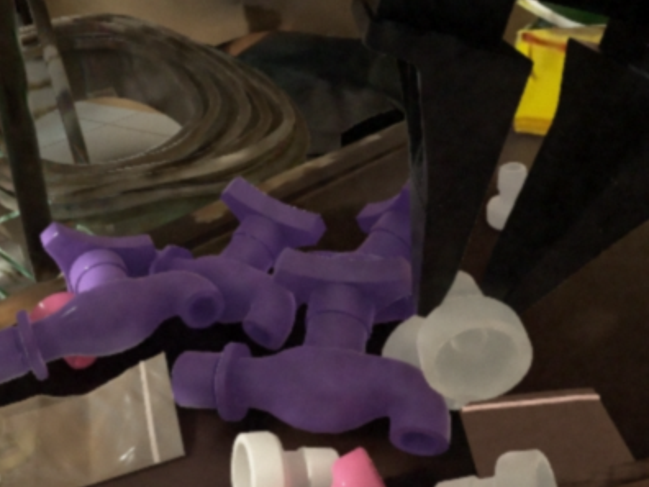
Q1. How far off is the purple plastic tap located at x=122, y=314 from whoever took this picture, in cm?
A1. 25.4 cm

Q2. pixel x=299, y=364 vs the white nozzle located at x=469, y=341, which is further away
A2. Pixel x=299, y=364

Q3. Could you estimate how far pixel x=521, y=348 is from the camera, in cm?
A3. 15.6 cm

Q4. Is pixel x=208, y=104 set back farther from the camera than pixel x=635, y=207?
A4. Yes

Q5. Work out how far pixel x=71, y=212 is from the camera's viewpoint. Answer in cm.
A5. 55.1 cm

